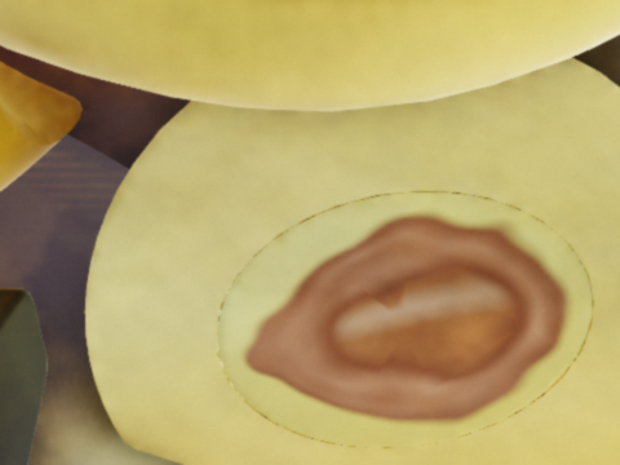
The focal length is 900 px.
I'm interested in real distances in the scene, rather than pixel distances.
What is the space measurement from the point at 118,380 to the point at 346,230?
0.029 m

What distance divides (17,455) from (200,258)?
0.97 inches

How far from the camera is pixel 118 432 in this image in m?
0.096

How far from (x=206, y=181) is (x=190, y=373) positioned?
2.1 centimetres

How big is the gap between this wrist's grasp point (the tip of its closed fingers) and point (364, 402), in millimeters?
13

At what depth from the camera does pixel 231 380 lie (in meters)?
0.095

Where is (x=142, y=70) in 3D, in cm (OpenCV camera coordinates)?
(-0.8, -0.8, 4.5)

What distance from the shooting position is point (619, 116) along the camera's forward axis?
3.29 inches

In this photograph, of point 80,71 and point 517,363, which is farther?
point 517,363

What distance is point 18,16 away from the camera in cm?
4.1

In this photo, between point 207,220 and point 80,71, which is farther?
point 207,220

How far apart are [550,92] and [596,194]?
0.011 m

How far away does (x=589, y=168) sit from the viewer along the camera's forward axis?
0.085m

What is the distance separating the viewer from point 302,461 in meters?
0.098

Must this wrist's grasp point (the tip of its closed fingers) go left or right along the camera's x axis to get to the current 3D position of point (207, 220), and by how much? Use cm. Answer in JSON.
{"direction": "left", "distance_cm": 2.0}

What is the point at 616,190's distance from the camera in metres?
0.086

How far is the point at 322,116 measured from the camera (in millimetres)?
85

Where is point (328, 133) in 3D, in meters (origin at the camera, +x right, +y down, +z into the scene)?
(0.002, -0.009, 0.086)

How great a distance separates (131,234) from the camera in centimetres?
8.9

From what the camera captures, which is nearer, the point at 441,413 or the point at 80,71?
the point at 80,71

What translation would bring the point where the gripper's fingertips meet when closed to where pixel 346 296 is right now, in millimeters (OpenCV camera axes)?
(-6, -3, 5)

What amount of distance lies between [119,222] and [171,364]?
0.016 metres

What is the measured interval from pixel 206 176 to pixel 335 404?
0.028 meters

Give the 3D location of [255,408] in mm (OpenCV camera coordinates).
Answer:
(-6, 19, 96)
